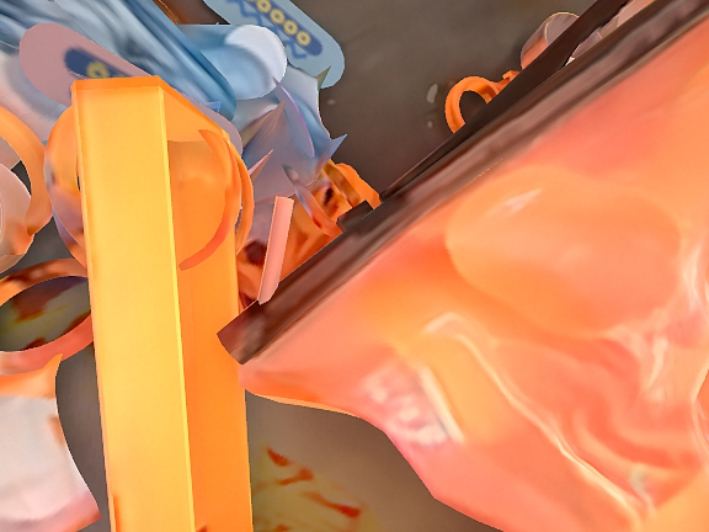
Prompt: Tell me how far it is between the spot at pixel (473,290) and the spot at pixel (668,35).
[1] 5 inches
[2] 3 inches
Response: 2

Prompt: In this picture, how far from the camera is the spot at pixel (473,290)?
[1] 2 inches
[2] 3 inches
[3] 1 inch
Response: 2

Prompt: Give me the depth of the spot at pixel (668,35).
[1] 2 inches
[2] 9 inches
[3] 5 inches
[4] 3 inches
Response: 4

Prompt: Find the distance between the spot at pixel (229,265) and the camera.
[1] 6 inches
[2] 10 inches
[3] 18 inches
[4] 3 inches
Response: 4

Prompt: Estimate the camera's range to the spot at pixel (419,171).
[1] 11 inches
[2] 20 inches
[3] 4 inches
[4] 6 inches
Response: 3

